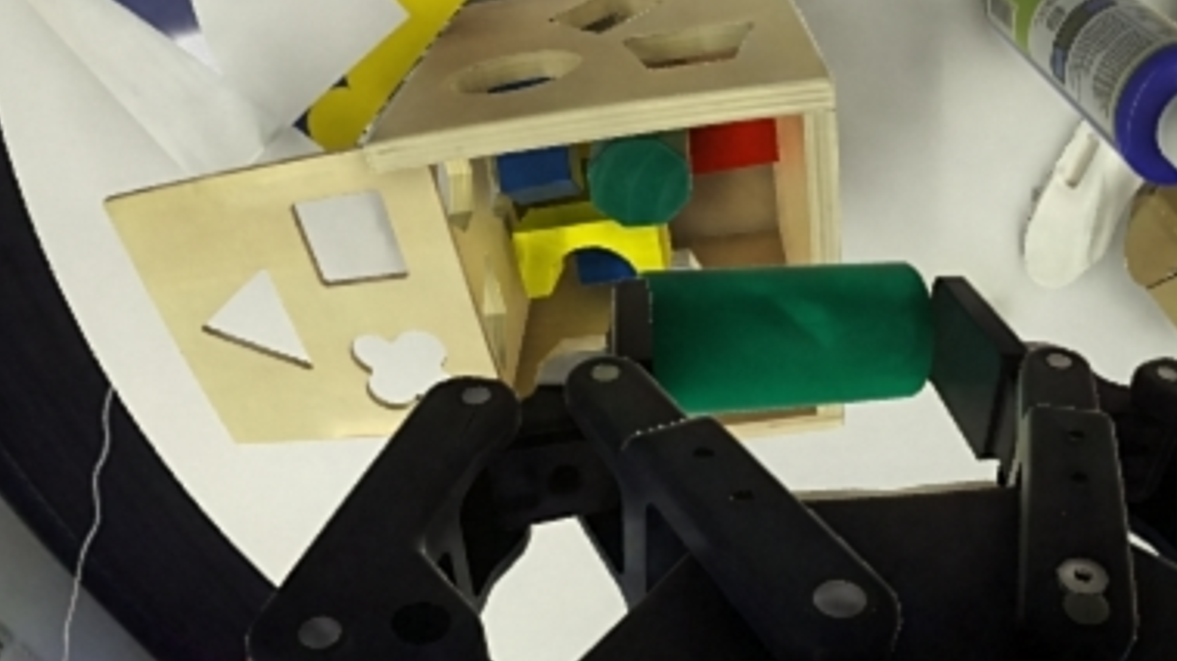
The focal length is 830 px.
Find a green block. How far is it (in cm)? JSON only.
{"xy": [889, 336], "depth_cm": 16.1}
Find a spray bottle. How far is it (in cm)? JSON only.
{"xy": [1122, 60], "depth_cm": 22.9}
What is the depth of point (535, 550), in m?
0.58
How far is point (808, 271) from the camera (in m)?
0.17
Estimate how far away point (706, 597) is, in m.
0.08
